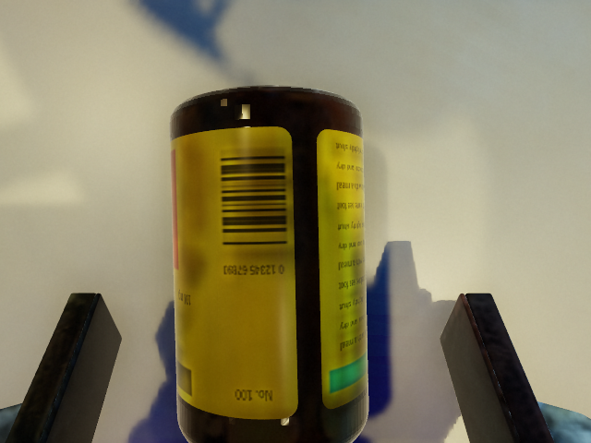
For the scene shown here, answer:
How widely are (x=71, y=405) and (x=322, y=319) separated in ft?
0.178

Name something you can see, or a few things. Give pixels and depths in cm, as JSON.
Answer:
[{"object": "brown bottle", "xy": [264, 233], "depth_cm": 8.9}]

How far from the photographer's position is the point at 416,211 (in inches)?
5.50

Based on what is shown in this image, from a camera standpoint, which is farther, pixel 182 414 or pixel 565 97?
pixel 565 97

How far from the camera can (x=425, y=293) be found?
0.460ft

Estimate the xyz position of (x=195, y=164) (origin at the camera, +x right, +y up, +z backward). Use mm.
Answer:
(-22, 12, -94)

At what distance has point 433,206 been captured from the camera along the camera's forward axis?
140mm

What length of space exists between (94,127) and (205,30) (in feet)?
0.154

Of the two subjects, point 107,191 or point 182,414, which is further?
point 107,191

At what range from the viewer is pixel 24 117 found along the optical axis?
0.449ft

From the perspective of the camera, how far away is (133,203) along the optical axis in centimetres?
13.8

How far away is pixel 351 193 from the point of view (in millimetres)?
99

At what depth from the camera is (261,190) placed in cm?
8.9

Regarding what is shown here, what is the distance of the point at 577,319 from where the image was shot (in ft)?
0.463

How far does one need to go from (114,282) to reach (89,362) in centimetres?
4.6

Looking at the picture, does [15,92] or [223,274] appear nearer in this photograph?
[223,274]

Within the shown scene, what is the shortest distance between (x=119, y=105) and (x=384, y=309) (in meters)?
0.107

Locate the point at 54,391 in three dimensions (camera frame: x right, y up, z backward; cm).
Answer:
(-4.7, -3.3, -8.4)
